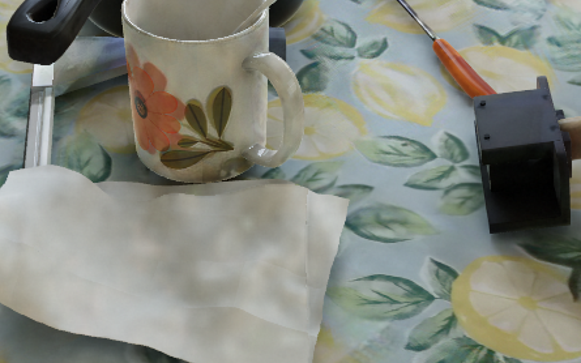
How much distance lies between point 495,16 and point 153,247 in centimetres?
36.6

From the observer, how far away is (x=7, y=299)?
47.0 cm

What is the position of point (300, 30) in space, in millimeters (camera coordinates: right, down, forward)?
(8, -112, 749)

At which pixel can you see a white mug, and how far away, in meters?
[178, 56], 0.543 meters

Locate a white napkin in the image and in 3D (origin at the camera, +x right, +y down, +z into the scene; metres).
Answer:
[255, 246], at (-0.019, 0.035, 0.538)

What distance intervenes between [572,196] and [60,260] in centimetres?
30.4

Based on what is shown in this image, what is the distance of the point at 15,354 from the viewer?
490 mm

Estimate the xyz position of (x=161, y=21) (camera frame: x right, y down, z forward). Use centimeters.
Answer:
(-7.8, -9.7, 61.0)

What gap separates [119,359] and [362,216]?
0.560 feet

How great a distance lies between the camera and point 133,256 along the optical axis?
0.533 meters

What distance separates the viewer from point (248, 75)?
0.566 m

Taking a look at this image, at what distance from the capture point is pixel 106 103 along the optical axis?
0.666 m

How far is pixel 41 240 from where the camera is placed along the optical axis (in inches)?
19.51

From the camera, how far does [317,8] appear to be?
0.777 meters

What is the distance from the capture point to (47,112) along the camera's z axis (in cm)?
63.4
